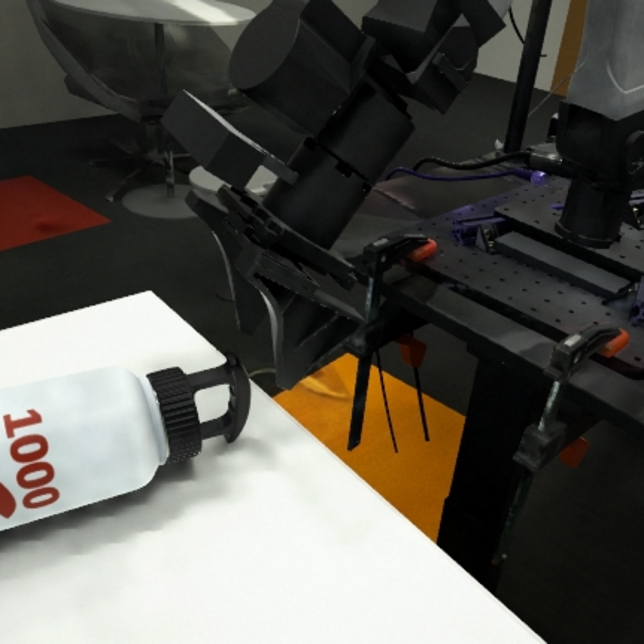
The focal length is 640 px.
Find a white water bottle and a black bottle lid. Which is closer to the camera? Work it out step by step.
White water bottle: pixel (67, 419), depth ≈ 40.5 cm
Black bottle lid: pixel (169, 388), depth ≈ 45.2 cm
Depths: 40.5 < 45.2
Closer to the camera: white water bottle
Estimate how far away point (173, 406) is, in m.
0.447
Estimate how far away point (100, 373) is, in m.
0.438
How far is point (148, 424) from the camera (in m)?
0.432
